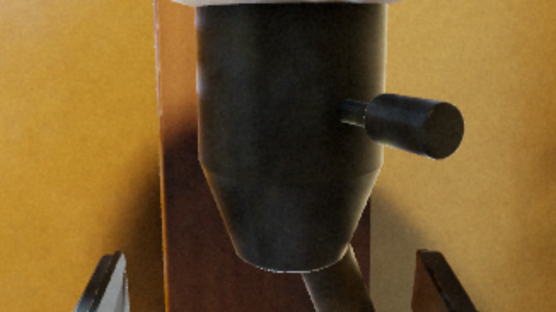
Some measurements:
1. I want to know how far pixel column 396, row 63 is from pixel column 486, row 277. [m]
0.283
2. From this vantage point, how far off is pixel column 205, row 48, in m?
0.118
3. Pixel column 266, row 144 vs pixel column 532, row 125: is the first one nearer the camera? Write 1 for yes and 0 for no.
1
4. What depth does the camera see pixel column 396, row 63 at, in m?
0.515
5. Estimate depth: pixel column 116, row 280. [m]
0.150
